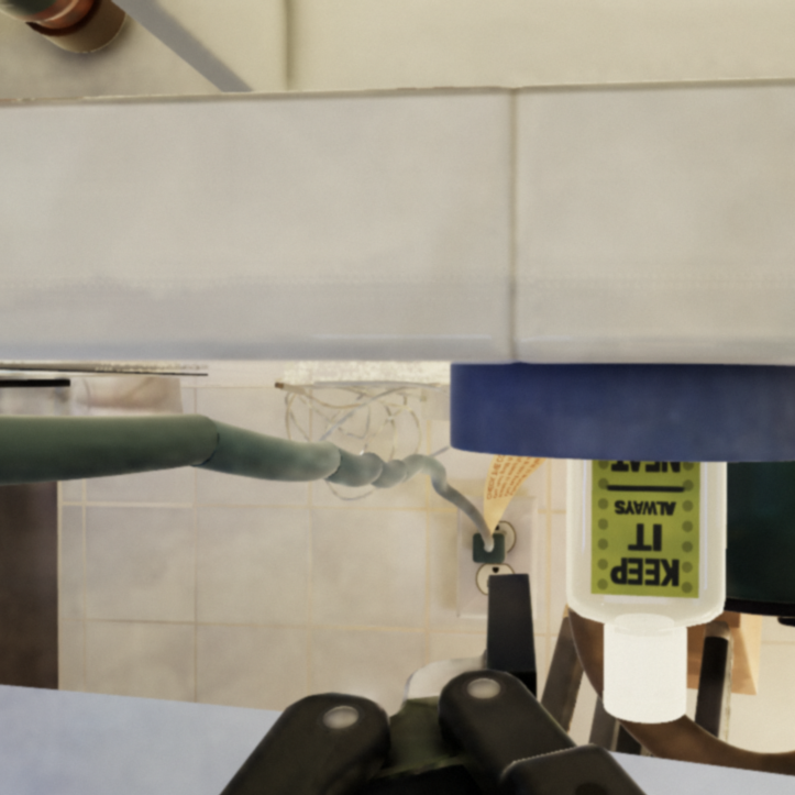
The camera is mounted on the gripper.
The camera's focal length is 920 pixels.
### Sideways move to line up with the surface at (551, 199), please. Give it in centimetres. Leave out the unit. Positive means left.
2.1

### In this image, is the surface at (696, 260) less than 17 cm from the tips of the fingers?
yes

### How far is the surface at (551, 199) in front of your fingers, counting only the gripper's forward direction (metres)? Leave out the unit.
0.041

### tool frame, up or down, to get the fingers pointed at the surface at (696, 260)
up

